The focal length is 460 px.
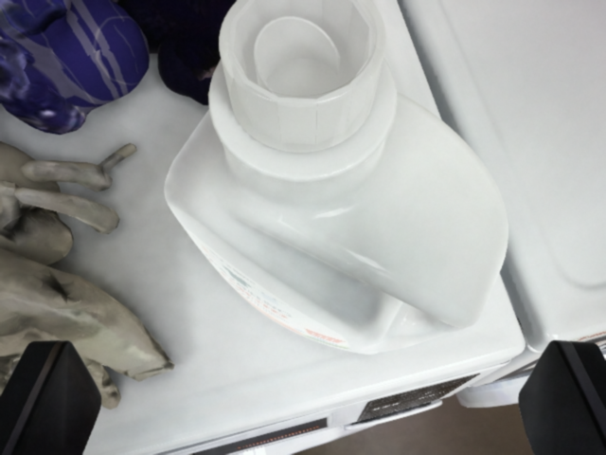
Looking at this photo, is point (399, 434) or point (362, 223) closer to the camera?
point (362, 223)

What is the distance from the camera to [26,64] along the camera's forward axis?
1.154 ft

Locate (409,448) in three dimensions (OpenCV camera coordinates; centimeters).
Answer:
(31.9, 66.3, 139.4)

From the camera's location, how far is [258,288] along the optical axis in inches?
9.57

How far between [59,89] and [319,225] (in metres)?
0.314

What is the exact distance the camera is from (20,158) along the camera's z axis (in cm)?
37.2

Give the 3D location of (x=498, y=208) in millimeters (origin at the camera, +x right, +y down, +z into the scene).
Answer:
(81, -8, 192)

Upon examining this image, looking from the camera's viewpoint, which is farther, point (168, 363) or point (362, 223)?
point (168, 363)

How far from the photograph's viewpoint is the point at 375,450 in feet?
4.567

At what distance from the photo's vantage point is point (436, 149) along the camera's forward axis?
0.581 ft

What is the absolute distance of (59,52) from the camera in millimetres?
368

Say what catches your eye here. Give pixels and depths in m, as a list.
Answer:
- white laundry detergent bottle (423, 203): 0.173 m

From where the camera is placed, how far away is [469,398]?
0.861m

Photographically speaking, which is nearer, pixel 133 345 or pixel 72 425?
pixel 72 425

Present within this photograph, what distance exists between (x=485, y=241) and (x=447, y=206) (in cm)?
2.7

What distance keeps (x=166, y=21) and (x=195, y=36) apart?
1.08 inches

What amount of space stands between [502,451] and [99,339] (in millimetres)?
1414

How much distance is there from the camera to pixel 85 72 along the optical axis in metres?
0.382
